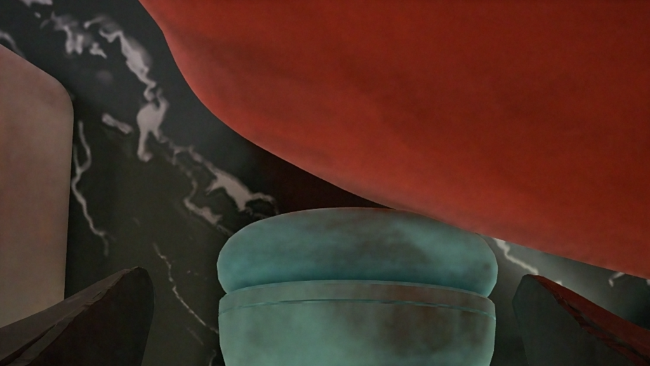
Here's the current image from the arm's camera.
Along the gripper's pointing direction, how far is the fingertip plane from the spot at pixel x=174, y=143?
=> About 7.8 cm
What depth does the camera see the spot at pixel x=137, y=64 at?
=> About 22.8 cm
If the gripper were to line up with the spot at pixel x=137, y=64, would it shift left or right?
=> Left
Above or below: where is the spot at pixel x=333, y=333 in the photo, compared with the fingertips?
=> Below
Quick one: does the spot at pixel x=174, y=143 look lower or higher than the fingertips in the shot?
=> Higher
